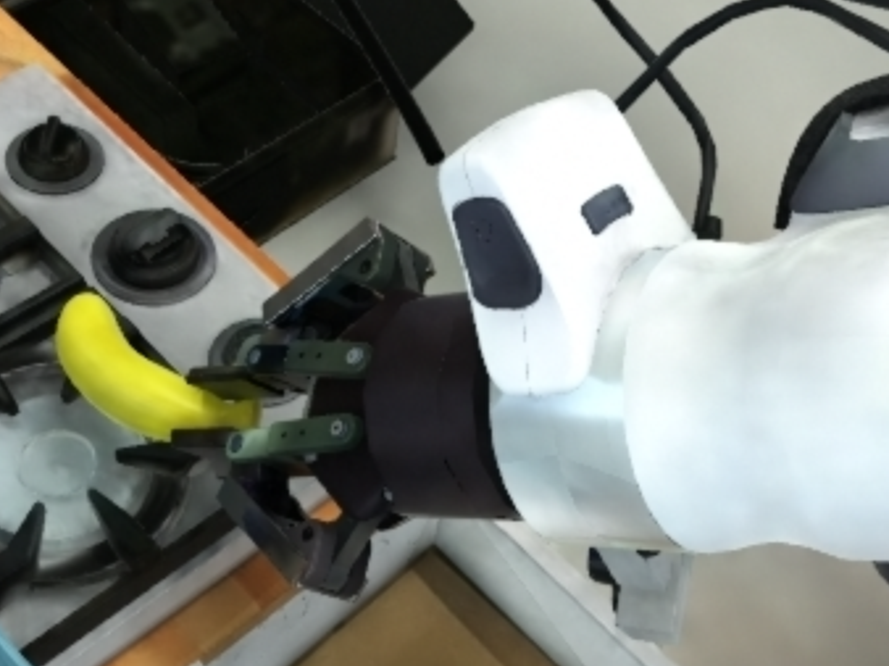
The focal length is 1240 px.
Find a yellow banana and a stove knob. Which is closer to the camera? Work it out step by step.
Yellow banana: pixel (114, 380), depth ≈ 48.0 cm
Stove knob: pixel (143, 238), depth ≈ 57.5 cm
Depths: 48.0 < 57.5
Answer: yellow banana
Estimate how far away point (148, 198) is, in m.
0.62
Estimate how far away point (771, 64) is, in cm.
164.9
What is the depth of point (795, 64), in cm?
165.6
